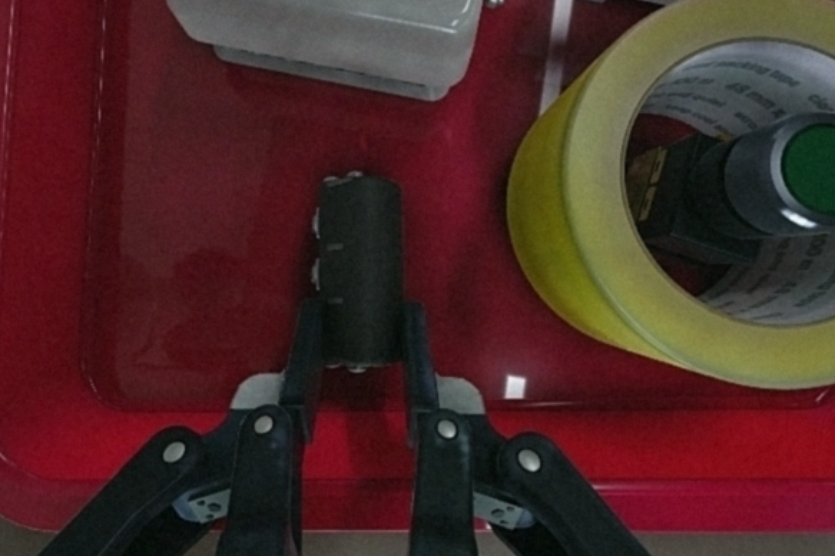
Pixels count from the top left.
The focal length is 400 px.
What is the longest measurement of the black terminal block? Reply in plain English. The span of the black terminal block along its longest direction is 6.3 cm.
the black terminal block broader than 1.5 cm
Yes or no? Yes
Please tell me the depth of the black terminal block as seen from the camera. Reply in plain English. The depth of the black terminal block is 12.7 cm.
